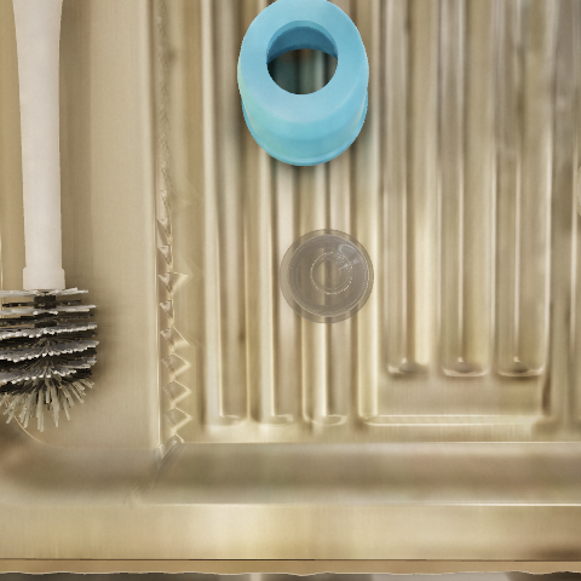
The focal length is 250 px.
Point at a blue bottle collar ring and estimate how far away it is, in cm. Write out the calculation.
Position in the image: (329, 30)
Endpoints: (238, 82), (367, 82)
Size in pixels = 367 - 238 = 129 px
Physical size ≈ 4.3 cm
Depth = focal length × physical size / size in pixels = 250 × 4.3 / 129 = 8.3 cm
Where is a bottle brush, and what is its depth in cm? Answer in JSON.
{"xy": [36, 361], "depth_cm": 8.7}
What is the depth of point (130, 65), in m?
0.102
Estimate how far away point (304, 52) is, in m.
0.104
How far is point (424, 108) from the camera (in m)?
0.102
